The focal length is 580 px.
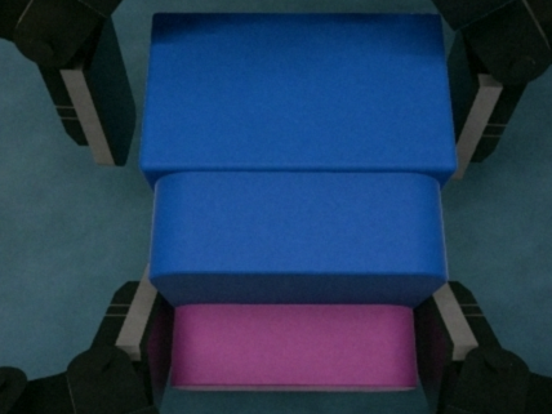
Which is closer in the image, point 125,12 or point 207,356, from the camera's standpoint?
point 207,356

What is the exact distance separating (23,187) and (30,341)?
5.5 cm

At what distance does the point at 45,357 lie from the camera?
0.188 metres

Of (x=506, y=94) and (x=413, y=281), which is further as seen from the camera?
(x=506, y=94)

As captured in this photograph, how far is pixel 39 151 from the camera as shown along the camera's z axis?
213mm

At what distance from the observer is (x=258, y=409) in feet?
0.601

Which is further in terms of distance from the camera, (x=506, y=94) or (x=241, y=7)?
(x=241, y=7)

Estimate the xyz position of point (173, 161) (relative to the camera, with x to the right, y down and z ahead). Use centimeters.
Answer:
(-2.0, -0.9, 11.3)

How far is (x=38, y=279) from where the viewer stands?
197mm

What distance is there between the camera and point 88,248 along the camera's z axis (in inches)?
7.91

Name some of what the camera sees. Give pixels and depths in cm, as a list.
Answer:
- pink toy block (290, 332): 13.4 cm

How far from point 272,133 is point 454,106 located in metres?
0.053

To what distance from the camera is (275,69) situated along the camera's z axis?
0.394 ft

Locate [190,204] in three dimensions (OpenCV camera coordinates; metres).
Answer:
(-0.016, 0.000, 0.112)

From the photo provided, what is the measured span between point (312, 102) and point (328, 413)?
10.9cm

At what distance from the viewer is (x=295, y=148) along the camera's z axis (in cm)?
11.4

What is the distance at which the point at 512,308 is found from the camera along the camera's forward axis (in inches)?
7.67

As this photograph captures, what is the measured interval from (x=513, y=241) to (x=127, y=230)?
13.6 cm
